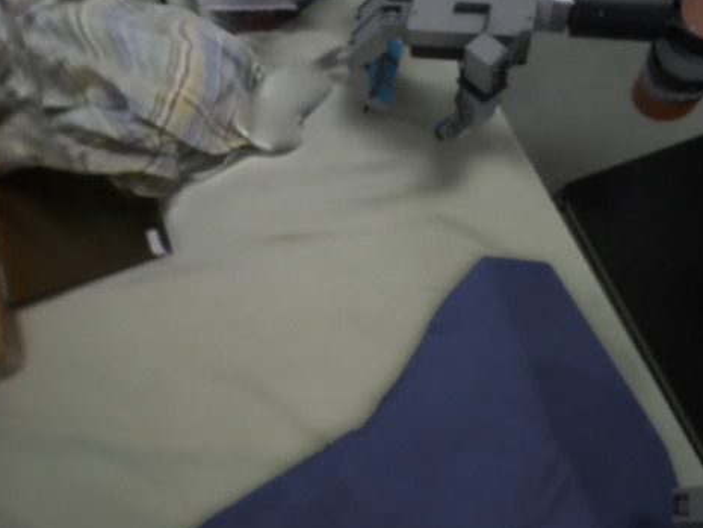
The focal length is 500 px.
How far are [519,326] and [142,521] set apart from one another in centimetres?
41.5

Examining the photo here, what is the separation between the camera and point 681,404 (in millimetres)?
587

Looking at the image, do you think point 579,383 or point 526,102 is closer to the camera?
point 579,383

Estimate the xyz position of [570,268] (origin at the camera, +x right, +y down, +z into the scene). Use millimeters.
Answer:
(254, 6, 566)

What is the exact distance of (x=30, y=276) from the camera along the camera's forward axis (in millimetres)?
529

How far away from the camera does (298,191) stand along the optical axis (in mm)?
582

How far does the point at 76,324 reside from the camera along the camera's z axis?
1.709ft

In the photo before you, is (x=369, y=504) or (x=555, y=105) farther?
(x=555, y=105)

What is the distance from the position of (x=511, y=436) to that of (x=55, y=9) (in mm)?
631

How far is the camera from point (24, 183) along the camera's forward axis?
564mm

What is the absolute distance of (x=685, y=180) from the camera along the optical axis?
2.236 ft

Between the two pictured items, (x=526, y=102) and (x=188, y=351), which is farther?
(x=526, y=102)

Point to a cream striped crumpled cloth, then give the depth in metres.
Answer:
[17, 93], 0.523 metres

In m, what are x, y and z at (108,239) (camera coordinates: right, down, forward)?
(-0.258, -0.025, 0.546)

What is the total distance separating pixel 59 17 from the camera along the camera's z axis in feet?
1.73

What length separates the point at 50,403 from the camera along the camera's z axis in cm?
49.3

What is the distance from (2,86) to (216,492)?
1.499ft

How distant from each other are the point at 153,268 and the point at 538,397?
42.6 cm
